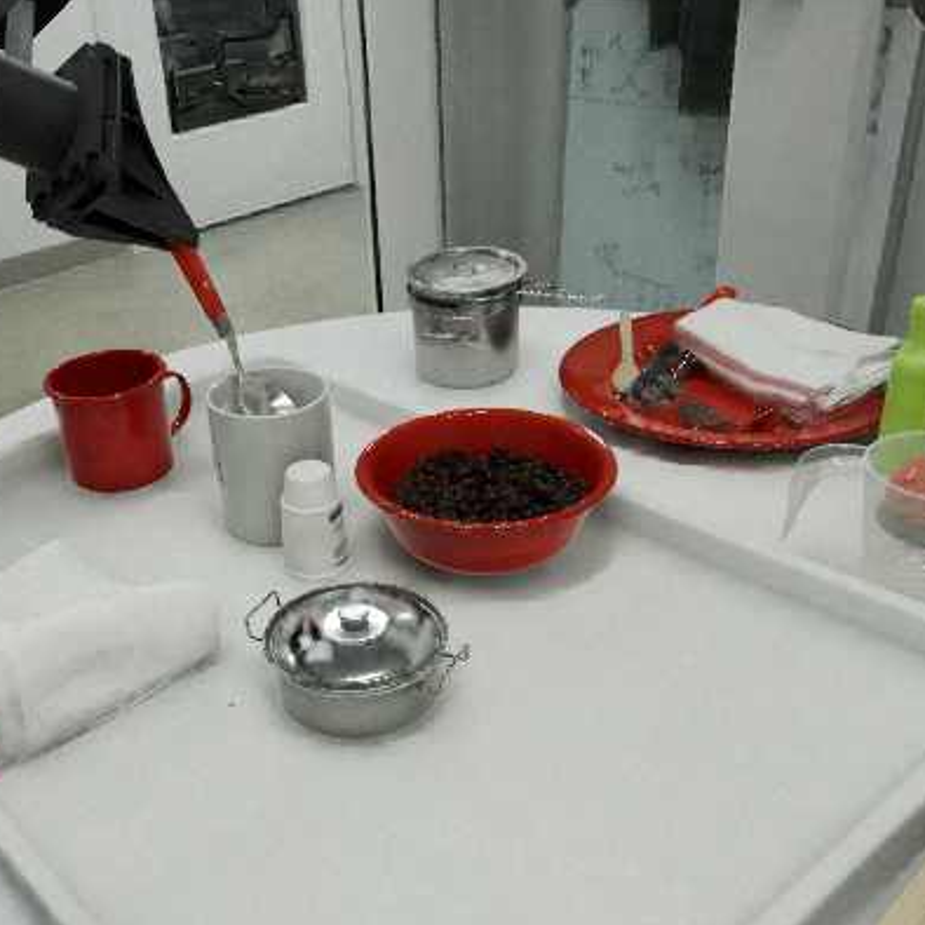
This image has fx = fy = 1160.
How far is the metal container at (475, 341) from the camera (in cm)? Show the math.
Real size: about 8.7 cm
Edge pixels: (413, 343), (518, 341)
Apparent size = sqrt((518 - 413)^2 + (343 - 341)^2) = 105 px
Distance from the camera = focal length * real size / apparent size = 1160 * 8.7 / 105 = 96.1 cm
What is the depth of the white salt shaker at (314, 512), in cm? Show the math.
Real size: about 7.7 cm
Edge pixels: (313, 460), (317, 581)
Apparent size = sqrt((317 - 313)^2 + (581 - 460)^2) = 121 px
Distance from the camera = focal length * real size / apparent size = 1160 * 7.7 / 121 = 73.8 cm
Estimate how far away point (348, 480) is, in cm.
84.7
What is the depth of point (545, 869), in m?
0.518
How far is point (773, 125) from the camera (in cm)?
151.3
